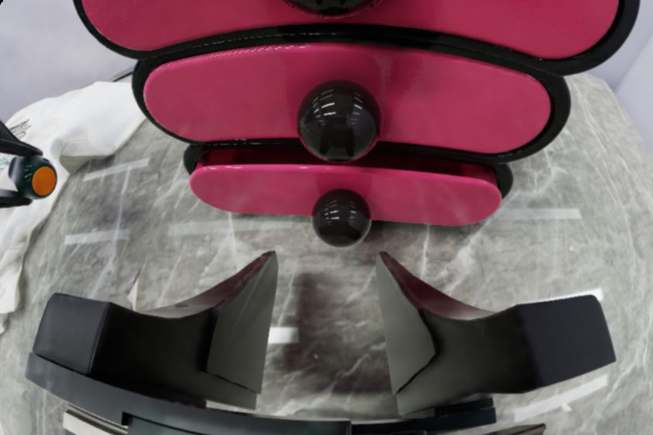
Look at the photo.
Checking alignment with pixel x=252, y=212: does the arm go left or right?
left
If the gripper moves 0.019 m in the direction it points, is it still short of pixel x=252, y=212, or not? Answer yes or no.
yes
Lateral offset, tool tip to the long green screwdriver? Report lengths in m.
left by 0.160
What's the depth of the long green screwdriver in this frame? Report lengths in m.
0.094
